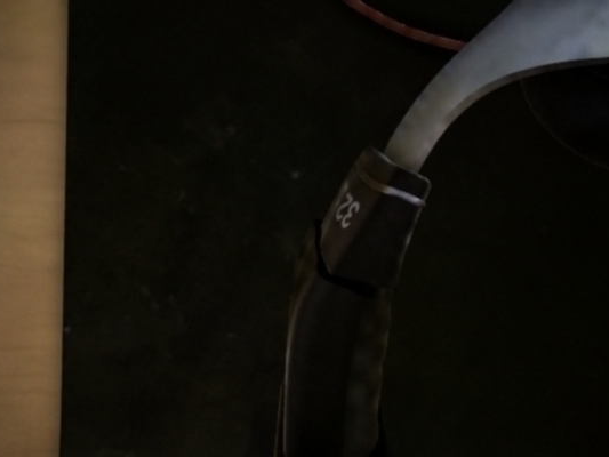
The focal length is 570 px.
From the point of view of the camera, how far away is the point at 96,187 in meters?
0.25

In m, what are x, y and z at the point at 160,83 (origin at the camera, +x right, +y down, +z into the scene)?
(-0.060, -0.060, 0.238)

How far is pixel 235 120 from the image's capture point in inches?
9.59

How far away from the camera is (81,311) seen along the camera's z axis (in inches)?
10.48

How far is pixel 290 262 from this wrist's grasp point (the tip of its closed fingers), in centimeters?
13.0

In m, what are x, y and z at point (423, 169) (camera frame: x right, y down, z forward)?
(0.053, -0.026, 0.254)

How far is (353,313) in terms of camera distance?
0.10 metres

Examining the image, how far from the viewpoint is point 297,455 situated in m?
0.11

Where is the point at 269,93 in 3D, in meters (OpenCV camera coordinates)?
(-0.015, -0.057, 0.241)

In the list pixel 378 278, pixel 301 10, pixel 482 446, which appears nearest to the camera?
pixel 378 278

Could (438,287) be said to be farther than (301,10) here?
Yes

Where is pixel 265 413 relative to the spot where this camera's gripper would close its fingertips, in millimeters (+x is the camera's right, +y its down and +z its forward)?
(-26, 48, 150)

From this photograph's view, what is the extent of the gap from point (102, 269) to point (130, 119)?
0.07 meters

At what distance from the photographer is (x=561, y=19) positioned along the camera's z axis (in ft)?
0.29

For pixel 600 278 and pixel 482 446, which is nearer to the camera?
pixel 600 278

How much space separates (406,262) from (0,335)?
195 mm

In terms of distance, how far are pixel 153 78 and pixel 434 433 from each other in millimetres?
222

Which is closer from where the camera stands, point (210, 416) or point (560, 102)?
point (560, 102)

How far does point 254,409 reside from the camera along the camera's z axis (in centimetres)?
28.7

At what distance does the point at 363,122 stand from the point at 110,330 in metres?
0.15

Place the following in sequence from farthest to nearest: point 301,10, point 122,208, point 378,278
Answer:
point 122,208, point 301,10, point 378,278

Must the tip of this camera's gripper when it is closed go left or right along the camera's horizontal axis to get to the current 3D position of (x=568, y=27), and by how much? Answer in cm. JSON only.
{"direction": "right", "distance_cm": 3.4}

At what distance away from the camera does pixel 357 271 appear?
9.9cm

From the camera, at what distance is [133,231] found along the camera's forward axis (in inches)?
10.07

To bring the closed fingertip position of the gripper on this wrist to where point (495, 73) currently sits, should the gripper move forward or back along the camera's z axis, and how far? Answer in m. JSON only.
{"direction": "back", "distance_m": 0.045}

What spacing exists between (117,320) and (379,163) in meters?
0.20

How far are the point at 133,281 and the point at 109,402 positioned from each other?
66mm
